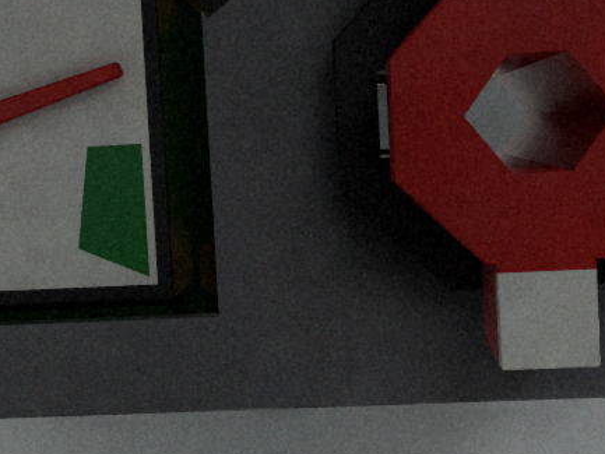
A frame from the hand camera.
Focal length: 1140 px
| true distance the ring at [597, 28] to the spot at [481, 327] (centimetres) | 4.3 |
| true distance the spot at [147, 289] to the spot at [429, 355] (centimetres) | 3.7 |
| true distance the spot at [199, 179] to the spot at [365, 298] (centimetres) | 3.3 |
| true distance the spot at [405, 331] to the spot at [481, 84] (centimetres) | 3.9 |
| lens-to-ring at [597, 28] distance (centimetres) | 11.3 |
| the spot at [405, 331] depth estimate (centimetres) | 14.1 |
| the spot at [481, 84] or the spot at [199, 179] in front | spot at [481, 84] |
